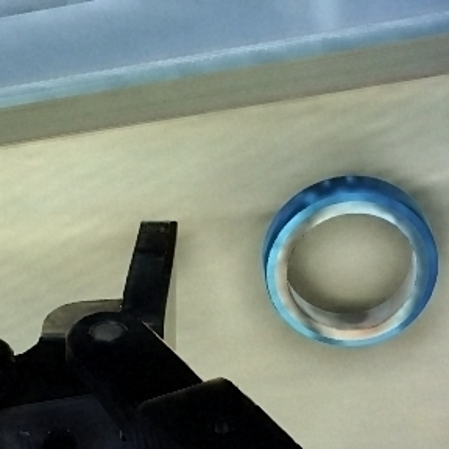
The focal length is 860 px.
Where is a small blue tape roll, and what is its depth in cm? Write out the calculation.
Position in the image: (409, 304)
Edges: (261, 261), (438, 261)
Span in the image = 438 - 261 = 177 px
Physical span ~ 3.6 cm
Distance from the camera = focal length * physical span / span in the image = 860 * 3.6 / 177 = 17.5 cm
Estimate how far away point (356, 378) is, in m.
0.198
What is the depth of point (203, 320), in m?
0.194
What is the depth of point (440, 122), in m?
0.172
